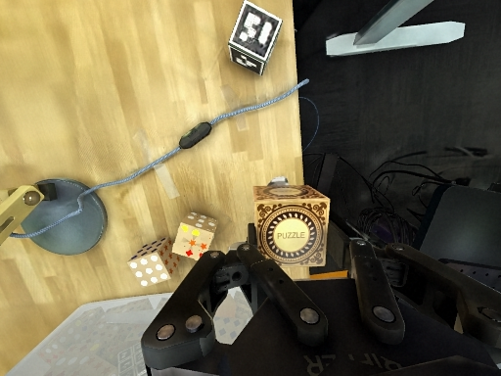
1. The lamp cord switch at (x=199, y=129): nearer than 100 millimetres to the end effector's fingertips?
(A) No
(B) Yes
A
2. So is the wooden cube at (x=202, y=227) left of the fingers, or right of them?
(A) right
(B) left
B
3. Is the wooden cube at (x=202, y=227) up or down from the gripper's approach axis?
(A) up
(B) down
B
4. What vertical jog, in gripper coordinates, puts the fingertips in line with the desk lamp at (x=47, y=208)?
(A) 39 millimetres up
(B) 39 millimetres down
B
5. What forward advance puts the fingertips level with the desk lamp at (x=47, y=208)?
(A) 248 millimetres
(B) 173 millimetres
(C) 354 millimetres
B
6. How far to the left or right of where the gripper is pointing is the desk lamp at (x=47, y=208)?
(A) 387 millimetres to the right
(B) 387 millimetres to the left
B
